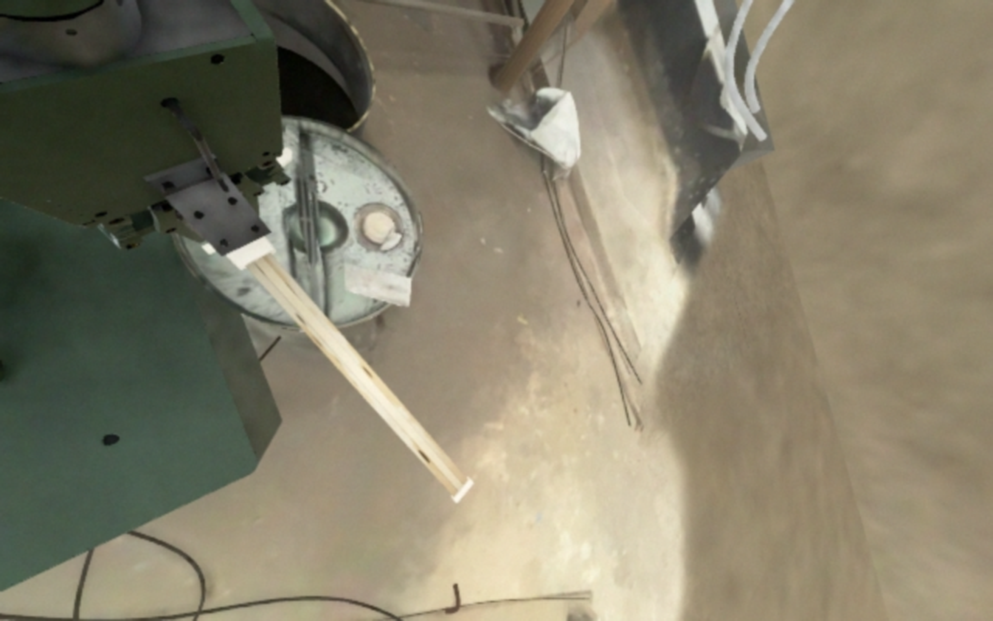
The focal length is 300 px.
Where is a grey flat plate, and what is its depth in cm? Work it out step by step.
Pixel: (401, 292)
Edges: (344, 274), (409, 293)
Size in the image = sqrt((409 - 344)**2 + (293 - 274)**2) = 68 px
Real size ~ 8.8 cm
Depth = focal length * real size / size in the image = 300 * 8.8 / 68 = 38.8 cm
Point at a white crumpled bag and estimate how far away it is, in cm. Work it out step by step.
Pixel: (548, 143)
Edges: (527, 99), (576, 161)
Size in the image = sqrt((576 - 527)**2 + (161 - 99)**2) = 79 px
Real size ~ 28.2 cm
Depth = focal length * real size / size in the image = 300 * 28.2 / 79 = 107.1 cm
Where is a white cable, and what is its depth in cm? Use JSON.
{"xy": [731, 48], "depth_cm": 71.9}
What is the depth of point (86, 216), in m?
0.128
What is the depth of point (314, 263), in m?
0.365
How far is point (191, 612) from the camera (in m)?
0.544
